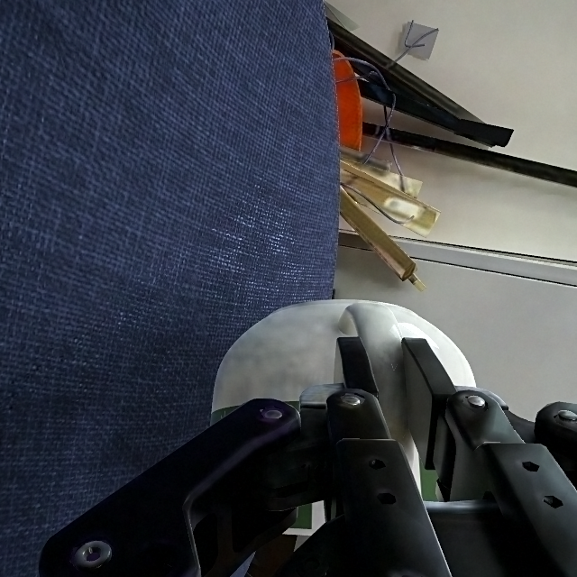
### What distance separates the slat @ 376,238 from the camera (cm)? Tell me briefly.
I'd say 94.1 cm.

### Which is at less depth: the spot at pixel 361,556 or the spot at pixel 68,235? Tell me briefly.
Looks like the spot at pixel 361,556.

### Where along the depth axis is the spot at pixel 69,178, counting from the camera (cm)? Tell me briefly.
Roughly 22.4 cm.

